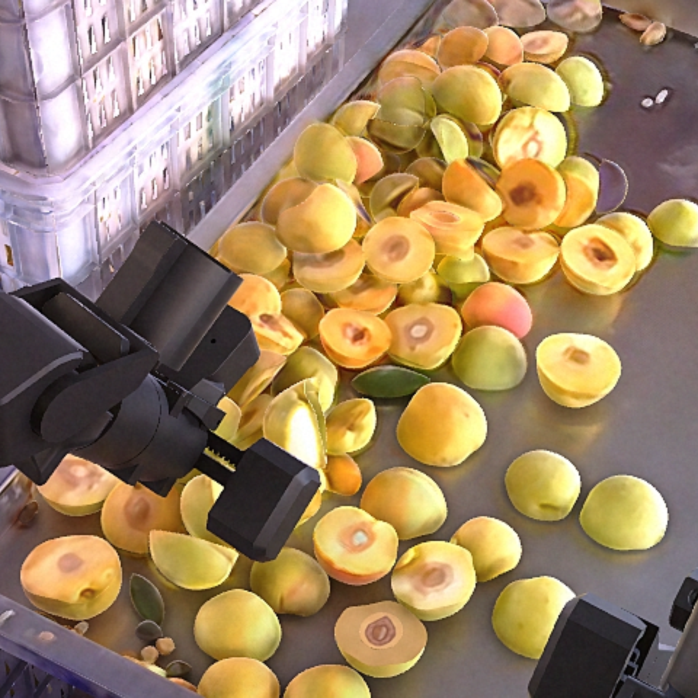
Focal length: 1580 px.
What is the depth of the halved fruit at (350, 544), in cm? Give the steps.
Real size ~ 6.5 cm
Edge pixels: (315, 527), (392, 566)
Size in the image = sqrt((392 - 315)**2 + (566 - 527)**2) = 86 px
Distance from the camera = focal length * real size / size in the image = 1580 * 6.5 / 86 = 119.4 cm
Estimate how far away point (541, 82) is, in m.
1.568
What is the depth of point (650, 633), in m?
0.779
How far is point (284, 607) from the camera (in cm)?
116.6
